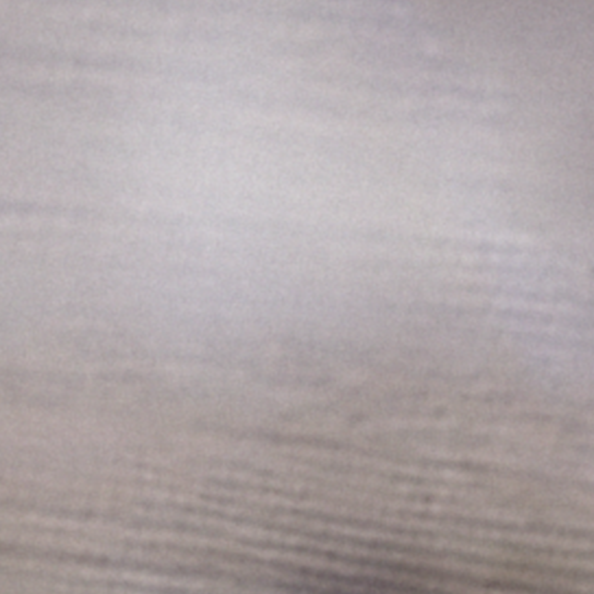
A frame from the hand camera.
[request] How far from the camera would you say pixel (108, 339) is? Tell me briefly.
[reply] Close to 0.158 metres.
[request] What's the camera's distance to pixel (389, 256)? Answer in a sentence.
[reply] Its depth is about 0.150 metres.
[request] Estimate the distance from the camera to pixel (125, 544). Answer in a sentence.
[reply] That's 0.164 metres.
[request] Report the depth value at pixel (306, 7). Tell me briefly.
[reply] About 0.146 metres.
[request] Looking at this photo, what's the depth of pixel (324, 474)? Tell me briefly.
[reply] Looks like 0.157 metres.
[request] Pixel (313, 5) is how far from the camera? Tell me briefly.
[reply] Roughly 0.146 metres.
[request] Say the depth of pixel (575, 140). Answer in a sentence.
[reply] It's about 0.144 metres away.
